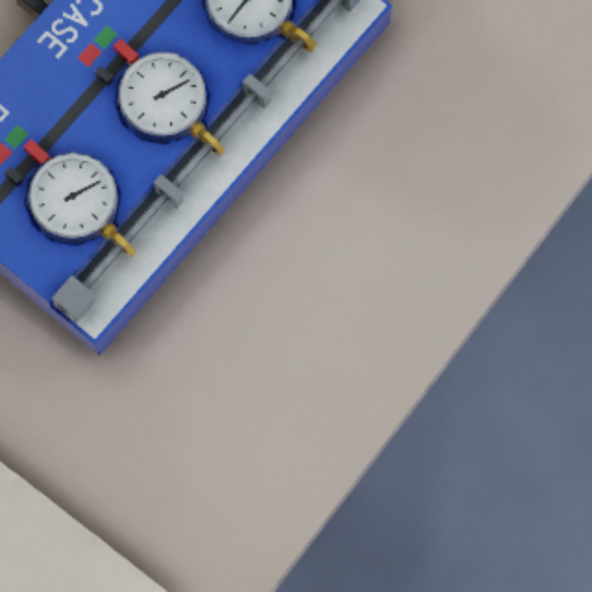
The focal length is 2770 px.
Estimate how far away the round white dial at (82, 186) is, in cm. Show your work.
Actual span ≈ 4.8 cm
Edge pixels: (70, 244), (90, 155)
Span in the image = √((90 − 70)² + (244 − 155)²) = 91 px
Distance from the camera = focal length × actual span ÷ span in the image = 2770 × 4.8 ÷ 91 = 146.1 cm
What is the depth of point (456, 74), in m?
1.520
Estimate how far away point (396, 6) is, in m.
1.528
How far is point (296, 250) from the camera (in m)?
1.497
